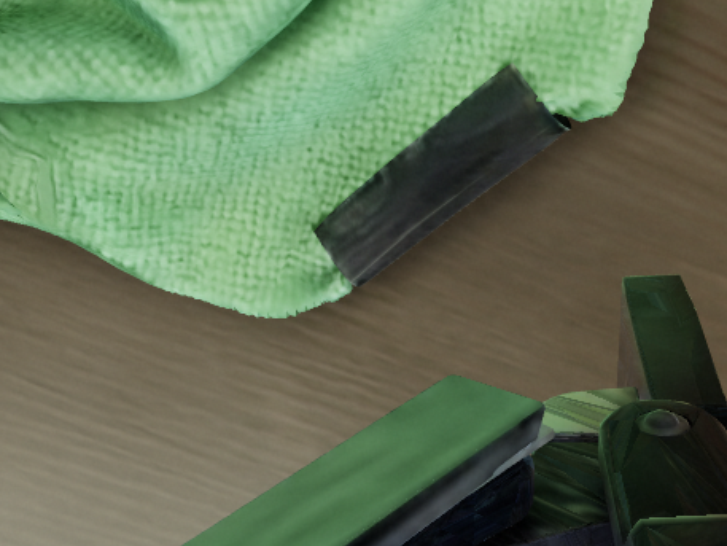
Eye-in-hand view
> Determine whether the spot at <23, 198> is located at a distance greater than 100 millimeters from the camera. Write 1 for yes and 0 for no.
1
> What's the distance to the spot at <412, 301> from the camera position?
267 millimeters
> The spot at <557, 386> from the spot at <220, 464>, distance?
71 millimeters
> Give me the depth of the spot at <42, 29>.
228 millimeters
